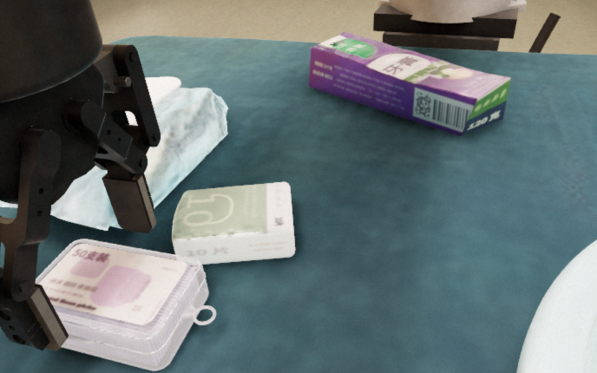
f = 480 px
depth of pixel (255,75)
Approx. 53.5 cm
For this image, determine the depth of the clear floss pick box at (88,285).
Approx. 25.1 cm
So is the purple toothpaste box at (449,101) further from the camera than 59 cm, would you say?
No
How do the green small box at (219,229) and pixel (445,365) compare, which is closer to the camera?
Pixel (445,365)
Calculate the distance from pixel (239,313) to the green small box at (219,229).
Approx. 5.0 cm
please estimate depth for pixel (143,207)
Approx. 27.1 cm
